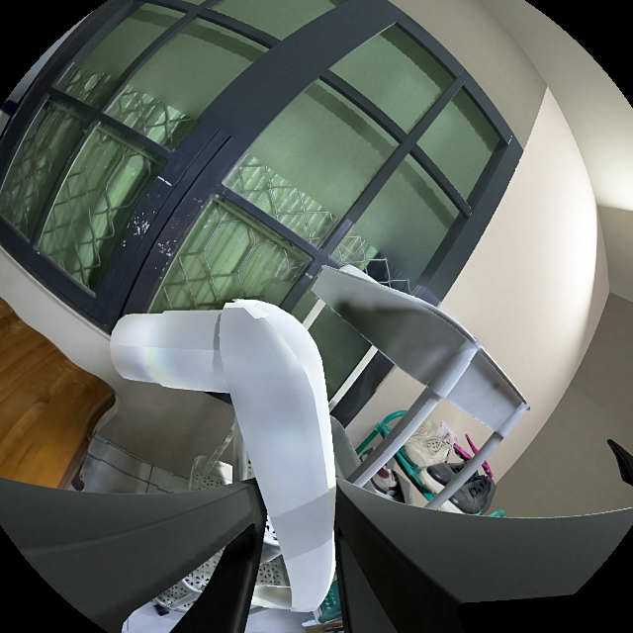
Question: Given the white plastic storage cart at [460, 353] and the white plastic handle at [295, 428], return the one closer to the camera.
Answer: white plastic handle

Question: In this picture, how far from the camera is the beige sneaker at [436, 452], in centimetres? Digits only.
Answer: 69.2

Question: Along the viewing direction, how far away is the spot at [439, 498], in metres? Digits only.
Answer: 0.256

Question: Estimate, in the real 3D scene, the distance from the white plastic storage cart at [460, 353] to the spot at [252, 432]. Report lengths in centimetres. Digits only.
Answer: 18.4

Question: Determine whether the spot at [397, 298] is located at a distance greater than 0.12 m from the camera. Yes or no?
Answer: yes

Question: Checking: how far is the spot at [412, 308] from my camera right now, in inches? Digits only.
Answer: 8.0

